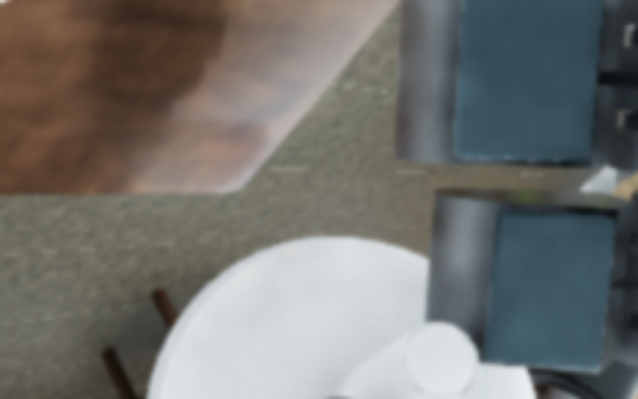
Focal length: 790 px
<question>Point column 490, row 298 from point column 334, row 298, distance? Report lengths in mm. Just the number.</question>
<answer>36</answer>
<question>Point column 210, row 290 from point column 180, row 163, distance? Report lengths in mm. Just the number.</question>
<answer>479</answer>
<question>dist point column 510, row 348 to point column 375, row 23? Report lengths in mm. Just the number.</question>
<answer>543</answer>
